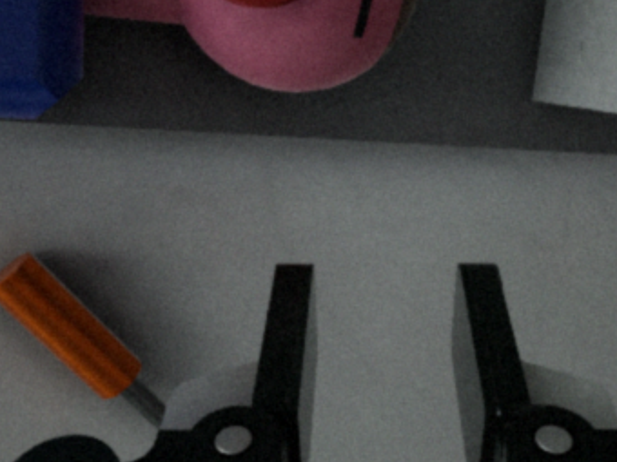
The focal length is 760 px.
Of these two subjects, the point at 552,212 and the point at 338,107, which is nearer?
the point at 338,107

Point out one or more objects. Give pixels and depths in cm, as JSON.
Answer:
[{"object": "orange hexagonal rod", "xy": [60, 323], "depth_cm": 19.6}]

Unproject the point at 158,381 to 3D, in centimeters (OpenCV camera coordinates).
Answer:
(-4.2, 4.3, 22.2)

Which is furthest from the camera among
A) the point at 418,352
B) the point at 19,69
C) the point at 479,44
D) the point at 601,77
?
the point at 418,352

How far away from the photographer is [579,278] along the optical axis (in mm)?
258

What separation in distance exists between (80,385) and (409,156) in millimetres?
113

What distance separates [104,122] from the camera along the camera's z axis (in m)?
0.190

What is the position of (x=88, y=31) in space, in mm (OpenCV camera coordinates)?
(-52, -47, 184)

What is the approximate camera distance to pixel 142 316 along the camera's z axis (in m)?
0.216

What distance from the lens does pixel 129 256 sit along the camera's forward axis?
0.691ft

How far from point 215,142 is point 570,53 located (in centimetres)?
10.1

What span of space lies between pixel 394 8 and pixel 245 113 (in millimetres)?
55

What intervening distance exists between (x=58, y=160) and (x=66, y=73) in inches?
1.93

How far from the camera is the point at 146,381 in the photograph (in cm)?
22.1

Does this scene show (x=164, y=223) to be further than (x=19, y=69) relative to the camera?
Yes

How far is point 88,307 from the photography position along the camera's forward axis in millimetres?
211

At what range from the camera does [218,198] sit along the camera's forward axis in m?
0.214

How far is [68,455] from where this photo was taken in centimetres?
9.7
